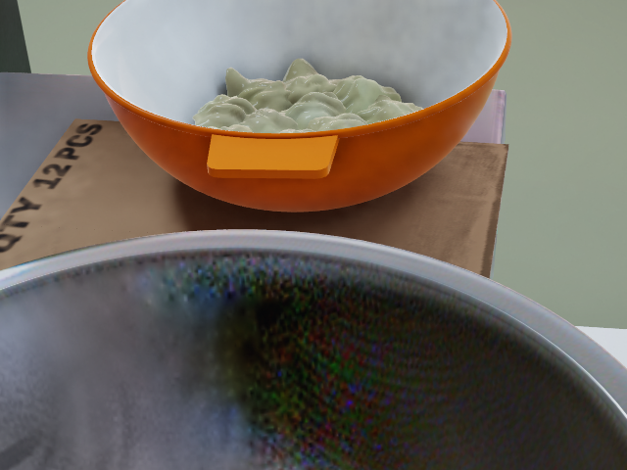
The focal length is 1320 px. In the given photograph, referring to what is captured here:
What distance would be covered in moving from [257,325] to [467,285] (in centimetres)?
7.4

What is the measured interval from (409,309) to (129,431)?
10.4cm

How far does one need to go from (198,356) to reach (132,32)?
271 millimetres

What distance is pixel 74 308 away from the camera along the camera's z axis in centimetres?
43.2

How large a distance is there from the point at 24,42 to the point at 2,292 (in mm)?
786

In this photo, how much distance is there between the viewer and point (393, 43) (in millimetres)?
700

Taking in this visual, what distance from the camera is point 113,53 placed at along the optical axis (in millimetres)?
645

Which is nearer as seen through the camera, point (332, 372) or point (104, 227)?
point (332, 372)

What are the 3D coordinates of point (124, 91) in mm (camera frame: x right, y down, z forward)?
(-92, -70, 646)

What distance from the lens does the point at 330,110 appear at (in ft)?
2.175

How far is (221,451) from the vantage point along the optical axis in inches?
17.64

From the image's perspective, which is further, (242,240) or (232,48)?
(232,48)

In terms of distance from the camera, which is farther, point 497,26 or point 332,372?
point 497,26

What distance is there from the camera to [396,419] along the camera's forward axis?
0.428 metres

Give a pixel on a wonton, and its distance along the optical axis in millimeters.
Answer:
[320,109], 661 millimeters

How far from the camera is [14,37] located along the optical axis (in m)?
1.146

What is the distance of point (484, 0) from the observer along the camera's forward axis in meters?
0.648

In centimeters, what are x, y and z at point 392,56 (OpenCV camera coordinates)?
(4.2, -9.5, 70.0)
